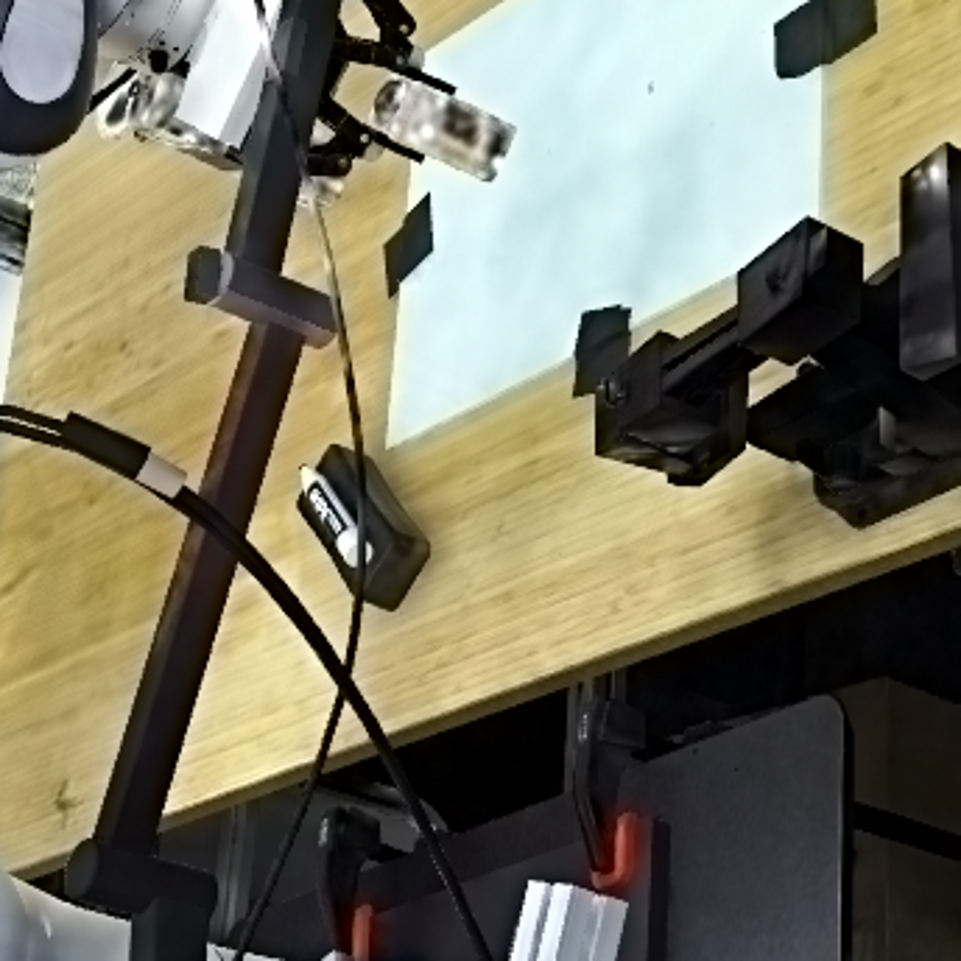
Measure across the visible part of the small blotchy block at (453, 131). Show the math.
Physical span ~ 8.6 cm
Opposite edges: (376, 97), (505, 155)
Span in pixels = sqrt((505 - 376)**2 + (155 - 97)**2) = 141 px
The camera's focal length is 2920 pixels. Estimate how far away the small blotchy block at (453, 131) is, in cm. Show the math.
Depth = focal length * physical span / span in pixels = 2920 * 8.6 / 141 = 178.1 cm
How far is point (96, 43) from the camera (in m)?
1.555
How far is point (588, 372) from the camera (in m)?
1.721
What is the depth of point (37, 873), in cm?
210.8
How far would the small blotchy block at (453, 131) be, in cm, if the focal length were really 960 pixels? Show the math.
Depth = focal length * physical span / span in pixels = 960 * 8.6 / 141 = 58.6 cm
